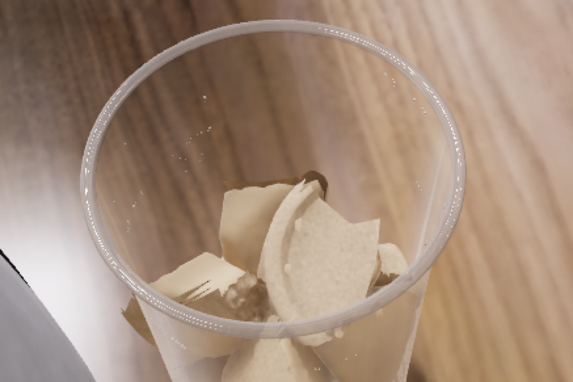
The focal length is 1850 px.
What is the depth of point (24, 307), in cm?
22.4
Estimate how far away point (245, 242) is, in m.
0.509
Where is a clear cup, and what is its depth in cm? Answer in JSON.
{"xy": [319, 88], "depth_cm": 49.6}
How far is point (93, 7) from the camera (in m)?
0.646
